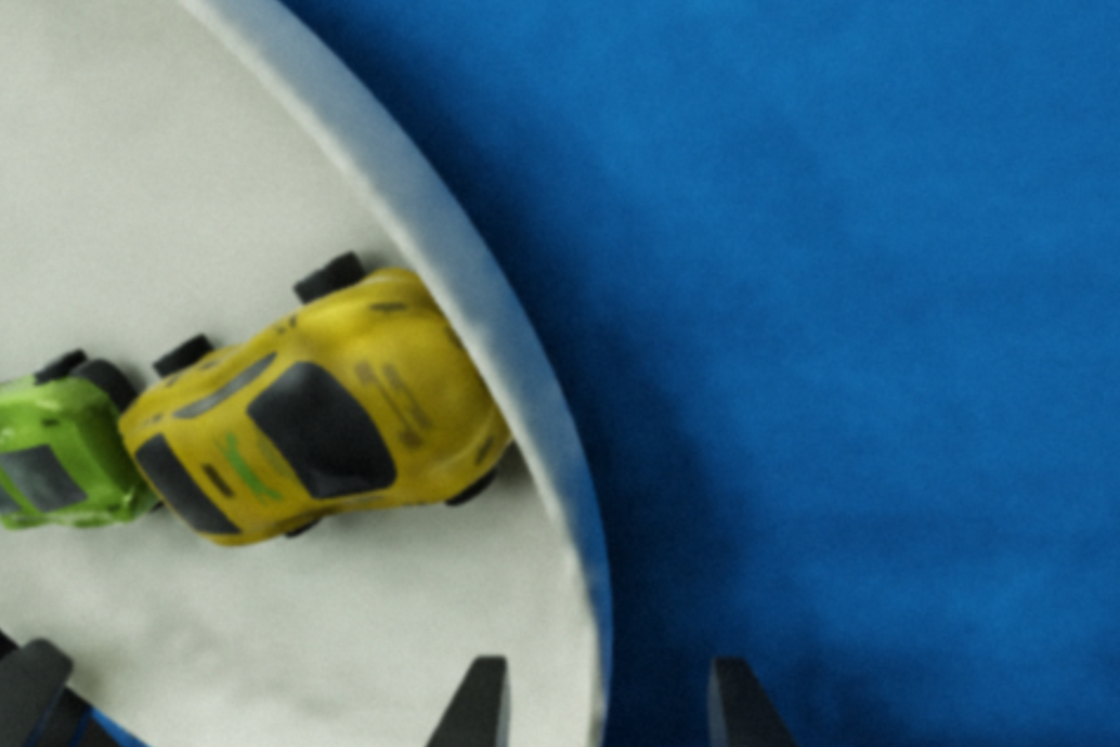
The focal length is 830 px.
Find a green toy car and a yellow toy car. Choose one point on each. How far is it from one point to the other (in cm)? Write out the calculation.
Green toy car: at (36, 438), depth ≈ 15.2 cm
Yellow toy car: at (369, 355), depth ≈ 10.6 cm
Gap in the image plane ≈ 7.5 cm
Depth gap = 15.2 − 10.6 = 4.6 cm
Distance = √(gap in the image plane² + depth gap²) = √(7.5² + 4.6²) = 8.8 cm
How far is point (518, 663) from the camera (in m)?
0.150
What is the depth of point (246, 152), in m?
0.117
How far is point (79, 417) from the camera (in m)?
0.149
